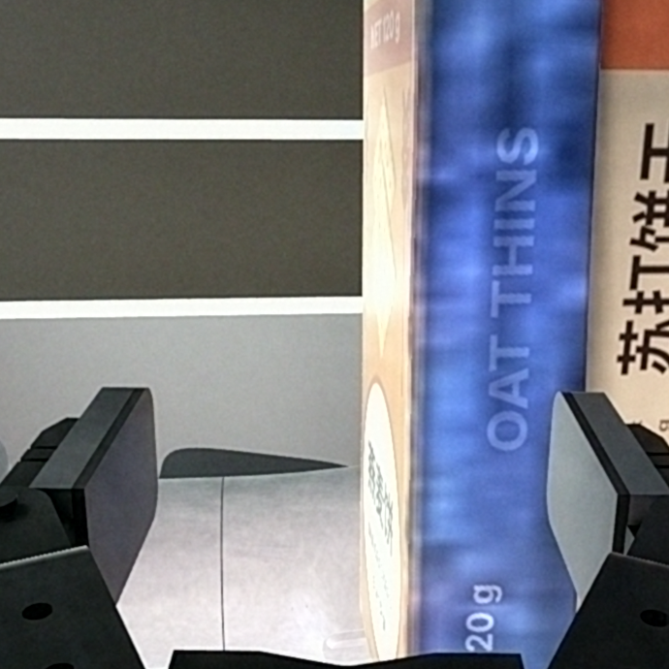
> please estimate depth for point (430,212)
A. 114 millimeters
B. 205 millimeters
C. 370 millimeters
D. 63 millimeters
B.
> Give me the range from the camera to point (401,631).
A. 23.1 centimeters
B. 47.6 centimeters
A.
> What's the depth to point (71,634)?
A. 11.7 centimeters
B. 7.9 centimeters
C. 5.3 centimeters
B.
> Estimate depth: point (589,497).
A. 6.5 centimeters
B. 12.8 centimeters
B.
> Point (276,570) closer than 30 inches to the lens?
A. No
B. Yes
B.
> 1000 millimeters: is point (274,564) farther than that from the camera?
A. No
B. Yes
A.
